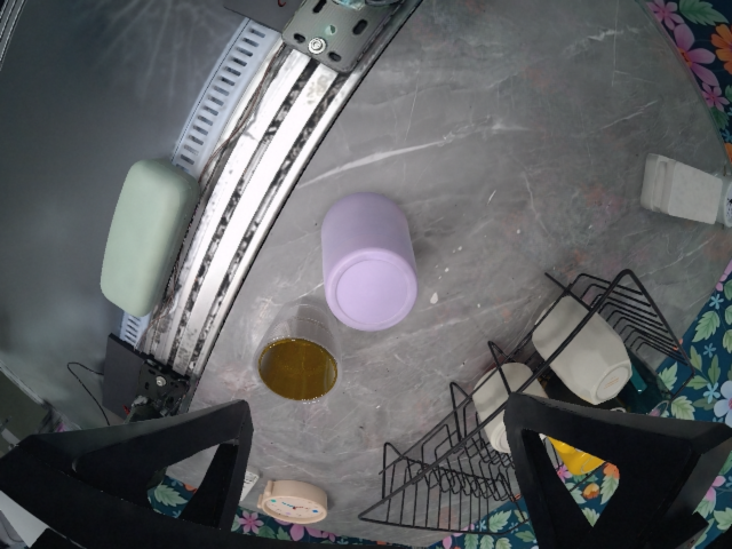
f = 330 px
Please verify whether the lens is less than 30 in from the black dish rack at [460, 440]. Yes or no?
=> yes
If I'm looking through this camera, how far away is the purple cup at [359, 232]? Reply in plain English.
=> The camera is separated from the purple cup at [359, 232] by 8.7 in.
In terms of distance to the camera, which is greater: the white rectangular box at [684, 182] or the round alarm clock at [302, 496]? Reply in plain English.
=> Checking the white rectangular box at [684, 182] against the round alarm clock at [302, 496], the farther from the camera turns out to be the round alarm clock.
From the camera, how far is the surface at [486, 236]? Reply in plain English.
=> In this image, the depth of the surface at [486, 236] is roughly 13.2 in.
So how far away from us is the brown glass cup at [291, 371] in this picture? Reply in plain English.
=> Looking through the camera, the brown glass cup at [291, 371] is about 12.9 in away.
As seen in the photo, which lies farther from the camera: the surface at [359, 525] or the green glasses case at [142, 247]? Reply in plain English.
=> Depth comparison of the surface at [359, 525] and the green glasses case at [142, 247]: the farther is the surface at [359, 525].
